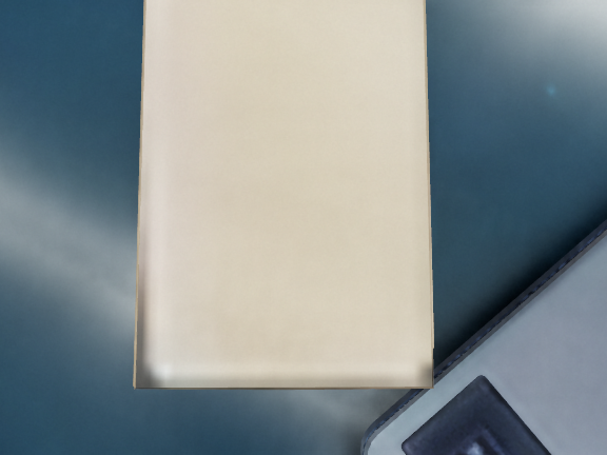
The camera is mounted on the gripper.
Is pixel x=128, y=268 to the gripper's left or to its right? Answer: left
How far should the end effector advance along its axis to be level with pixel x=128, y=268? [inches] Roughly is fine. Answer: about 5in
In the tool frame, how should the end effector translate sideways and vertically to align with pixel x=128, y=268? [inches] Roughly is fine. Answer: left: 3in, then down: 2in
